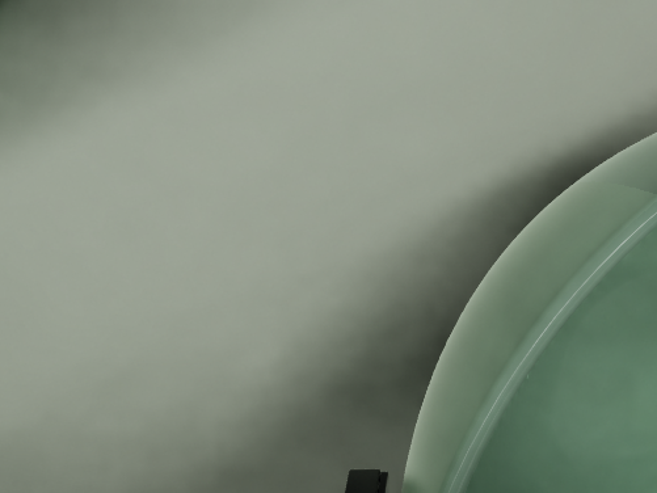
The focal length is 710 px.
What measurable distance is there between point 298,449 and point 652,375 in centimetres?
9.5

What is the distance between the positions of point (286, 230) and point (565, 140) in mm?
76

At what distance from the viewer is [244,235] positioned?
178 millimetres

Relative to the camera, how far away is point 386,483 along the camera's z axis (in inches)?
4.95

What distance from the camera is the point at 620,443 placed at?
0.189 m

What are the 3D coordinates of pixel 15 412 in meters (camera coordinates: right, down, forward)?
(-0.070, 0.037, 0.184)

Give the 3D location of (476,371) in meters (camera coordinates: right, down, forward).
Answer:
(0.020, 0.017, 0.098)

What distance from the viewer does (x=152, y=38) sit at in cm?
16.2

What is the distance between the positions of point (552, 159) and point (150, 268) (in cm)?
10.3

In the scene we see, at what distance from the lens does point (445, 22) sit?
0.548 feet

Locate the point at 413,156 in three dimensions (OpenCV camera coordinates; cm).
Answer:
(2.1, -2.3, 17.6)

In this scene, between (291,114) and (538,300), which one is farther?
(291,114)

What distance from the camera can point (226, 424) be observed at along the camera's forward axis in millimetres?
192

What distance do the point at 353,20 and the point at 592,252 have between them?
98 millimetres

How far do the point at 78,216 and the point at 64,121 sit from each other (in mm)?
22

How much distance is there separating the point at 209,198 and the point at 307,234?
25mm

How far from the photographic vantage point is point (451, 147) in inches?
6.96

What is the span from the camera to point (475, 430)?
92 mm

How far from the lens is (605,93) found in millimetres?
177
